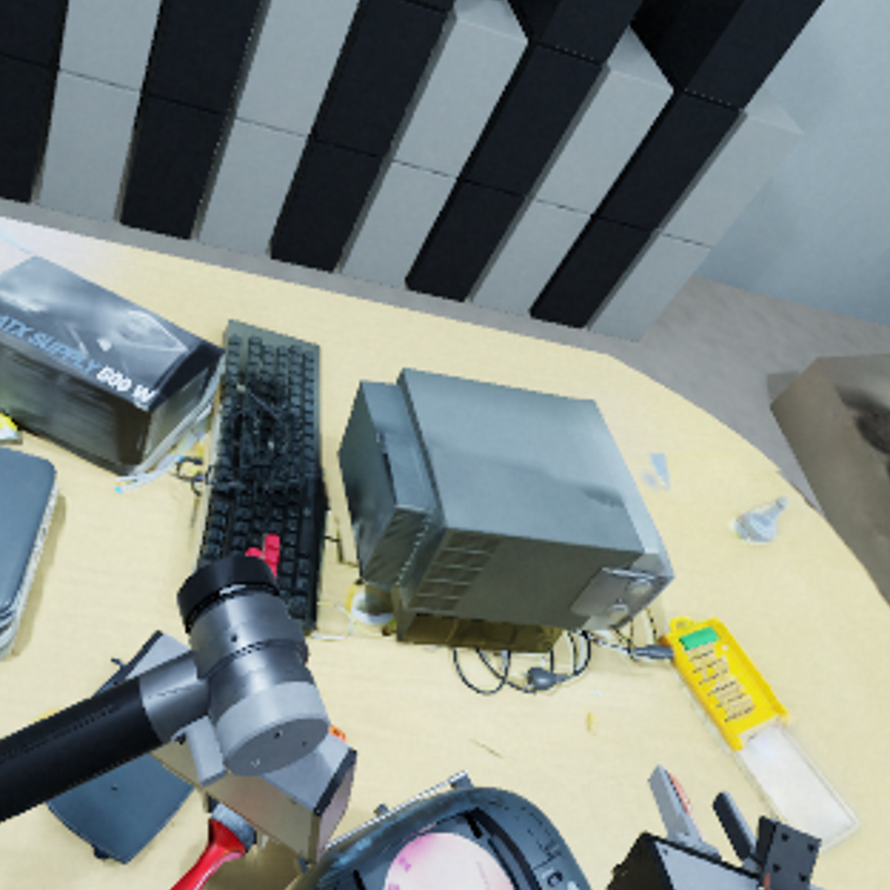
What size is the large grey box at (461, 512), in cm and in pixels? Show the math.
Physical size ~ 31.7 cm
Edge pixels: (353, 533), (632, 480)
Apparent size = sqrt((632 - 353)**2 + (533 - 480)**2) = 284 px
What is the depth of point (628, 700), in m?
1.04
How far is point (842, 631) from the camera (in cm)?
125.4
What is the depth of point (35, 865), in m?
0.72
